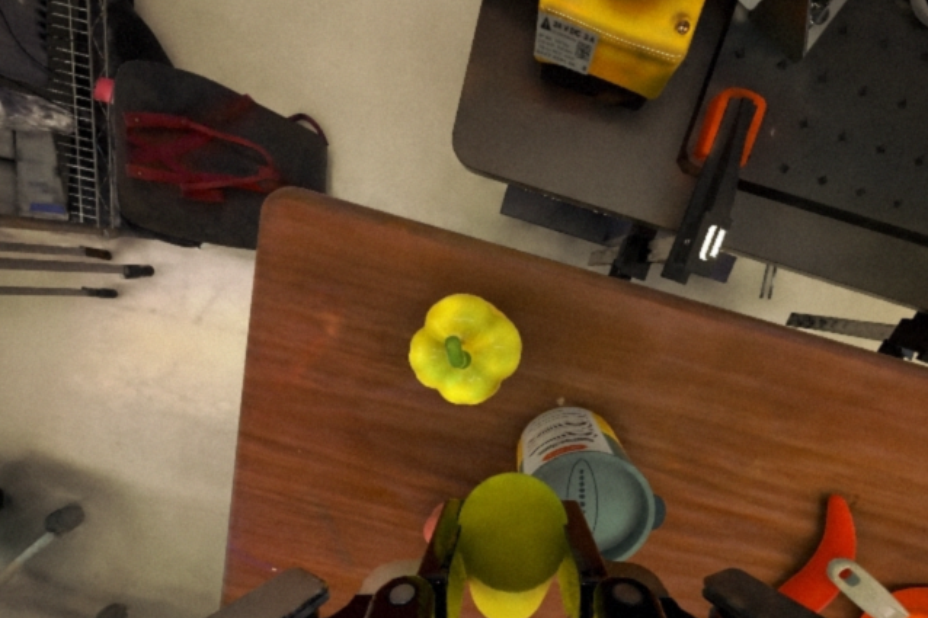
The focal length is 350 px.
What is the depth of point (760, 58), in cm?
20.1
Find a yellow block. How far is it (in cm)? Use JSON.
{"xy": [528, 519], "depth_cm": 9.2}
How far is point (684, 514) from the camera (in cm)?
22.9
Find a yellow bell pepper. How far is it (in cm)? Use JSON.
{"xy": [460, 356], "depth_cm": 13.1}
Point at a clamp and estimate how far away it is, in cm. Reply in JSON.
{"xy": [733, 135], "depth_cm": 19.0}
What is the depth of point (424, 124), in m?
0.86
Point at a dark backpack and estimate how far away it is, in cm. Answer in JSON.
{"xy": [210, 185], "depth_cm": 67.7}
